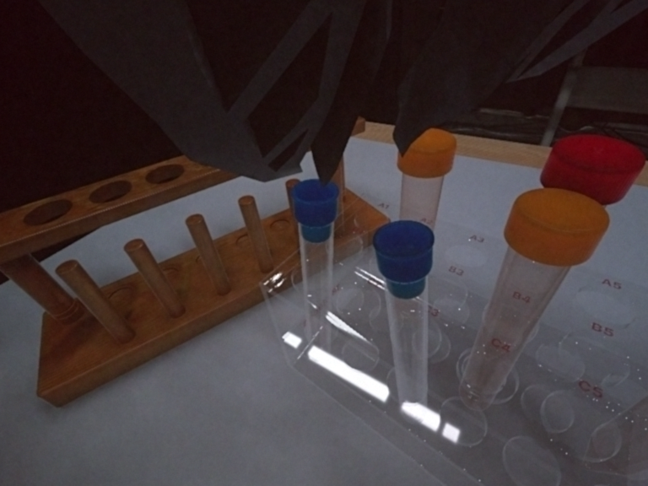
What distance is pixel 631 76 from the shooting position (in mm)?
1151

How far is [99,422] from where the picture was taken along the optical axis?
16.7cm

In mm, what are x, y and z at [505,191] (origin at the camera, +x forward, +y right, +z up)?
(286, 165, 46)

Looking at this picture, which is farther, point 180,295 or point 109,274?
point 109,274

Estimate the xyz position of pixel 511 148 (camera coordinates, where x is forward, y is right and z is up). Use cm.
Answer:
(38.4, 22.8, 11.5)

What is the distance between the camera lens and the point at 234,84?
32 millimetres

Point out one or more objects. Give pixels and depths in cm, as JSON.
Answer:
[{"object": "brown wooden rack", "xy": [197, 290], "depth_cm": 20.8}]

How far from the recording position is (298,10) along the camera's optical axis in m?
0.03

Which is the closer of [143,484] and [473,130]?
[143,484]

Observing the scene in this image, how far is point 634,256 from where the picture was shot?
0.708ft

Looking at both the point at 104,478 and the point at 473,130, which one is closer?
the point at 104,478

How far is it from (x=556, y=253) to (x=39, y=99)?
3.647ft

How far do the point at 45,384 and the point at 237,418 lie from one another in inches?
4.10

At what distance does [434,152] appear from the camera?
0.11 metres

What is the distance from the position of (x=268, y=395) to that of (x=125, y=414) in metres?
0.08

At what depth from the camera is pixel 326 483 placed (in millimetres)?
139

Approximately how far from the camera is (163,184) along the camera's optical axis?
0.17 m

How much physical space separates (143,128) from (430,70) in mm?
1144
